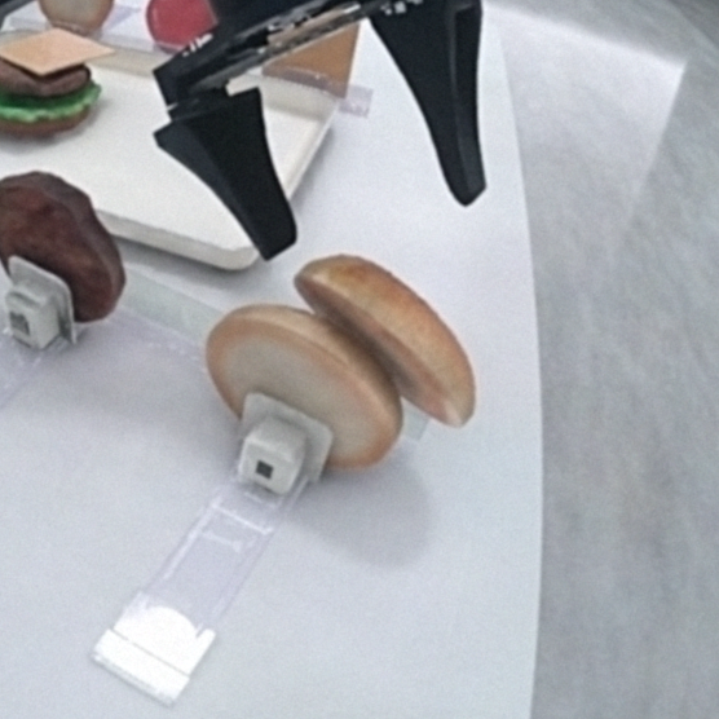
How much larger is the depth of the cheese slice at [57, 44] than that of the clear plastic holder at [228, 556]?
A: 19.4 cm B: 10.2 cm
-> A: 19.4 cm
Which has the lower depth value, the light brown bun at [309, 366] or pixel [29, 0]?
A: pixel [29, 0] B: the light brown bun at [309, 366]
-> B: the light brown bun at [309, 366]
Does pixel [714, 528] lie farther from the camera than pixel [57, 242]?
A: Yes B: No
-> A: Yes
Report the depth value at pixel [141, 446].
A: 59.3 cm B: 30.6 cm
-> B: 30.6 cm
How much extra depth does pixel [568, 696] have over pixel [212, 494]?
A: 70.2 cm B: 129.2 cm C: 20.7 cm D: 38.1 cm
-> A: 70.2 cm
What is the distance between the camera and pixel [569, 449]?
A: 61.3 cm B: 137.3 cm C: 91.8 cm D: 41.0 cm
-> B: 137.3 cm
